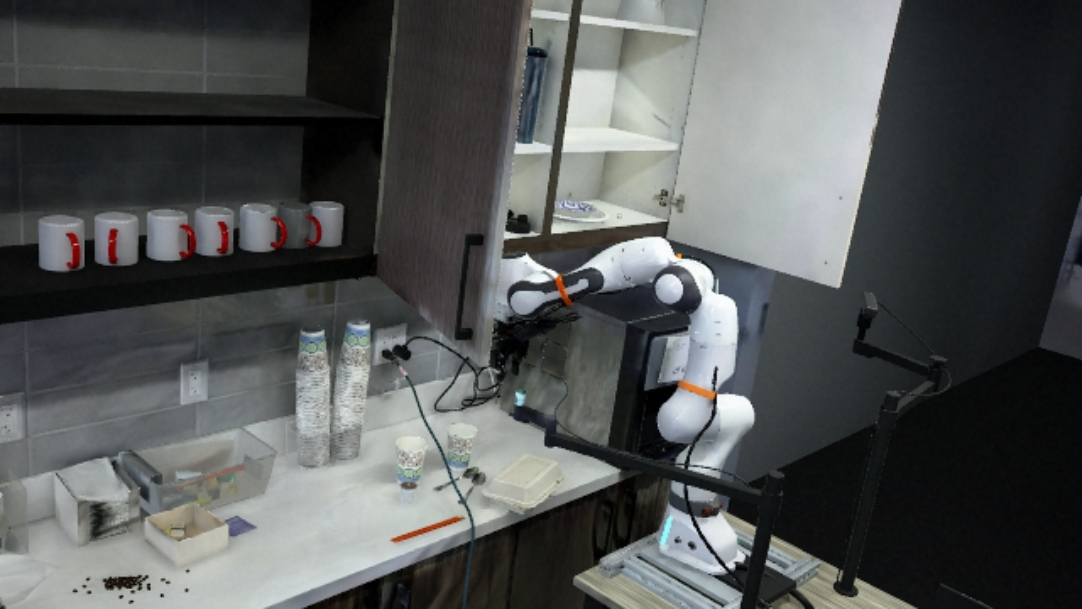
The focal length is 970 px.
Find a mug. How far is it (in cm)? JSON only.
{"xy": [65, 252], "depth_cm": 192.9}
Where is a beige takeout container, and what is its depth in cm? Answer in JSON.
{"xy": [533, 472], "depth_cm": 262.8}
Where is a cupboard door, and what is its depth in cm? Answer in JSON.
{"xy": [457, 97], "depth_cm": 192.9}
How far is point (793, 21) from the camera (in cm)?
281.2
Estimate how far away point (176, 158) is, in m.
2.275
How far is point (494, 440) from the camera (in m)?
2.981
